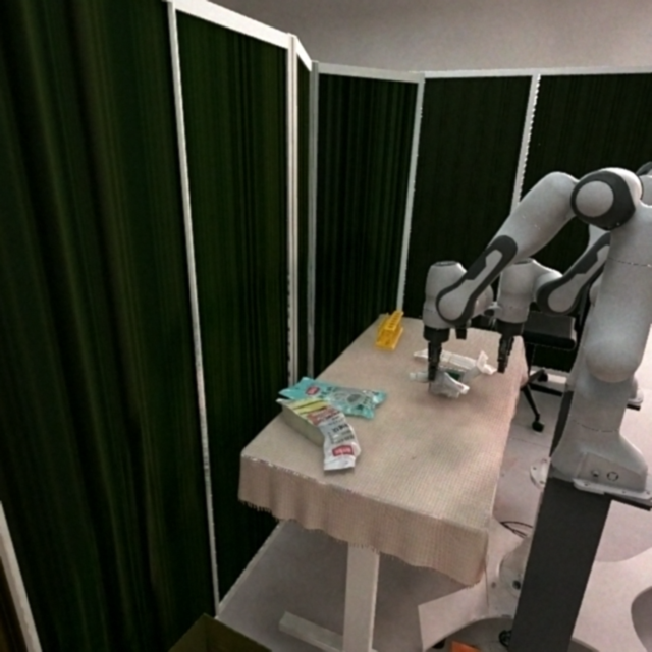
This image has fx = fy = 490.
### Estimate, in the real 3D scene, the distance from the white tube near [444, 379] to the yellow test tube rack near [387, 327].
0.48 meters.

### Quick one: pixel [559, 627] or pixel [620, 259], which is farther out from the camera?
Pixel [559, 627].

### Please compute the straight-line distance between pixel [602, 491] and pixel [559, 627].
0.46 meters.

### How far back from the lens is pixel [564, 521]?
1.21 meters.

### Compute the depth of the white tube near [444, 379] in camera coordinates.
1.43 meters.

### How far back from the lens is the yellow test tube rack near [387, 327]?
1.87 meters.

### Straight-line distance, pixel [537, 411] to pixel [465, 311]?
1.79 meters.

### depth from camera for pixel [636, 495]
1.11 meters.

